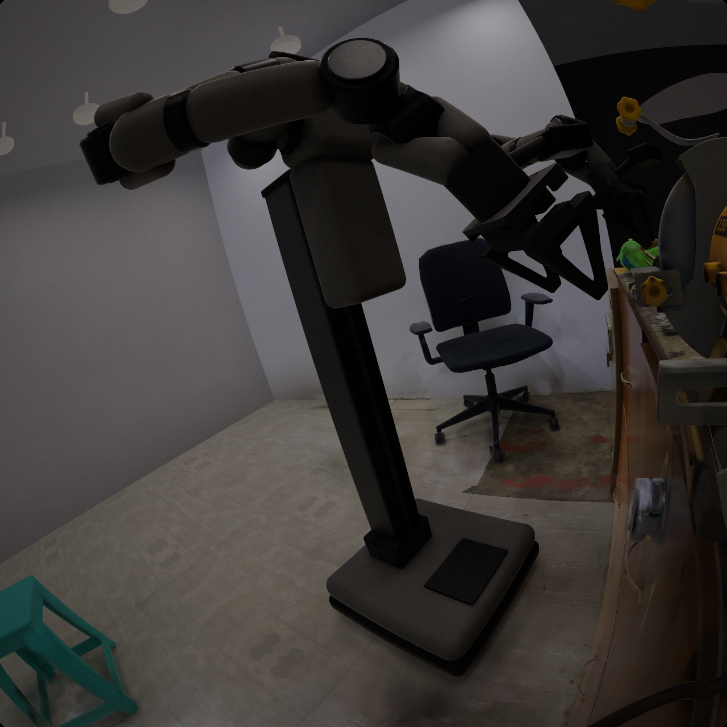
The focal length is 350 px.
how much farther the black office chair located at 451,293 is than the turquoise plastic stool located at 96,640 (cm) ... 103.7
the surface at 485,309 distance from viewpoint (cm) ... 180.8
depth reading for the surface at 650,122 (cm) ... 15.4
